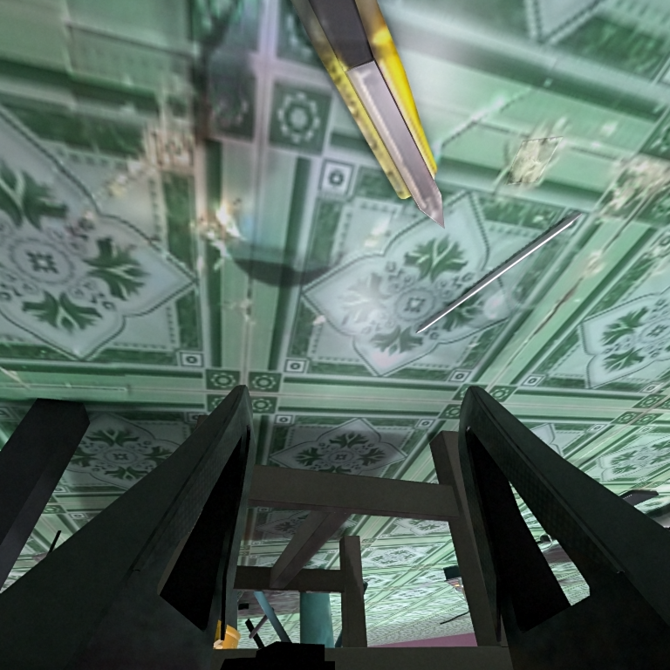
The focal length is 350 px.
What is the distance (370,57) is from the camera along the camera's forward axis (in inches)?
7.08

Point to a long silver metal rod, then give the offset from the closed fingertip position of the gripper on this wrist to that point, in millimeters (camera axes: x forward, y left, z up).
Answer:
(518,260), offset (184, -150, 85)

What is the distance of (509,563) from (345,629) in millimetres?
806

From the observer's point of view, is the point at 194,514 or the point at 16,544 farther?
the point at 16,544

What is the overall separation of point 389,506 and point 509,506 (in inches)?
13.83

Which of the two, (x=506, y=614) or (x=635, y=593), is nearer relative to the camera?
(x=635, y=593)

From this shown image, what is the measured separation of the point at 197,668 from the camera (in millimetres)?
78

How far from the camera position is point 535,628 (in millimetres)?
76

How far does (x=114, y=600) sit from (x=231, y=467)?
0.053 meters

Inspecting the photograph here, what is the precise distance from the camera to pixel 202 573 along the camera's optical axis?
0.088 m

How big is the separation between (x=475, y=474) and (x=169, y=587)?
86mm

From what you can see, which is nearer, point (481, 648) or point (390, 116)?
point (390, 116)

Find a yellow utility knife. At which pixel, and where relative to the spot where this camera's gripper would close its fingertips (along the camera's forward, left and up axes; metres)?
(350, 43), offset (0.063, -0.001, 0.168)

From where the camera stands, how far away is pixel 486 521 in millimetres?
94

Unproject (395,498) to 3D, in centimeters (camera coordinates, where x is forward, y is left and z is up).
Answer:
(42.0, -7.3, -19.8)

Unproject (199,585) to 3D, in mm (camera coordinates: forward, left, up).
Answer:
(87, 34, -63)

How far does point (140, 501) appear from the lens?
0.065 m

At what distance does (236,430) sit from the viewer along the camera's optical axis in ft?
0.312

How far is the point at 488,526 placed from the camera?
0.096m
